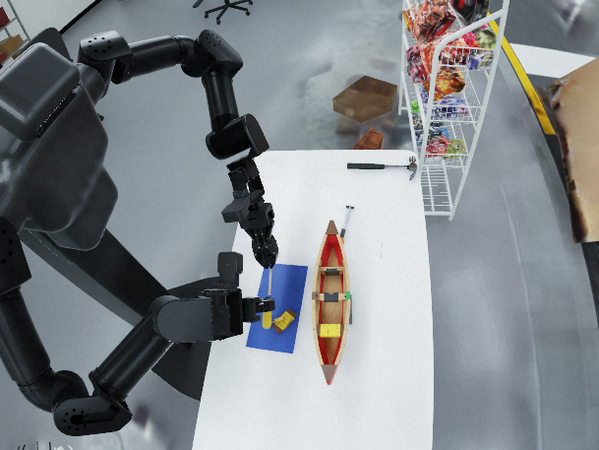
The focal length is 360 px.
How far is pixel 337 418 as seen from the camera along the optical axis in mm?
801

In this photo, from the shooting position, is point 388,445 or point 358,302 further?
point 358,302

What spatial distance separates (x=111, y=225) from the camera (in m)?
2.23

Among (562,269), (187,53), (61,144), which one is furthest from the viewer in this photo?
(562,269)

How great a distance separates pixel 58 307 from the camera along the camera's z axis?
192.4 centimetres

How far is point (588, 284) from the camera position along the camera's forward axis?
1.55 metres

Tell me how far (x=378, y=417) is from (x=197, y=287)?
1057 millimetres

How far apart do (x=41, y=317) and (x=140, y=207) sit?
101.9 cm

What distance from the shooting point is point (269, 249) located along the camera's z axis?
92.6cm

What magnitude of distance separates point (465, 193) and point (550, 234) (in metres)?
0.58

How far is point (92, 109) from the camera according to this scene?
0.59 metres

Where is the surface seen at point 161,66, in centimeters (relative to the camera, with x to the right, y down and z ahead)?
(-33.4, -37.9, 77.6)

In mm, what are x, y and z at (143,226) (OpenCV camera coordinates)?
(-1004, 21, 2190)

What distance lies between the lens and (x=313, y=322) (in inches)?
32.89

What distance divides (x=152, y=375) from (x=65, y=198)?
4.626 ft

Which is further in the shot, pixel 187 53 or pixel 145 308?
pixel 145 308

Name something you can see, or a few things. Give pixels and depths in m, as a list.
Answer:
- canoe (330, 361): 0.827 m
- hammer (375, 166): 1.204 m

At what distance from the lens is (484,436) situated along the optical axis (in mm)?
1282
